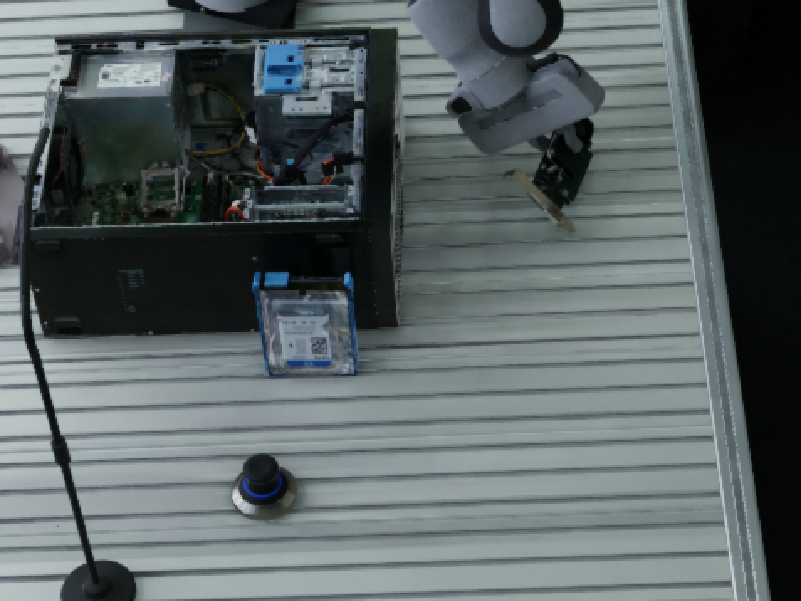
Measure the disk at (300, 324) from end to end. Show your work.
Actual size: about 11.7 cm
Opposite edges: (258, 324), (355, 324)
Size in the image = 355 - 258 = 97 px
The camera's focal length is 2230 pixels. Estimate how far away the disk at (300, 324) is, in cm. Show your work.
Depth = focal length * actual size / size in the image = 2230 * 11.7 / 97 = 269.0 cm
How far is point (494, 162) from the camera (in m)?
2.886
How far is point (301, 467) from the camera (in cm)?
256.6
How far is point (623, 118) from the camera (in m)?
2.926
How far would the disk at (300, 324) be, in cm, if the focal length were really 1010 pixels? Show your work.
Depth = focal length * actual size / size in the image = 1010 * 11.7 / 97 = 121.8 cm
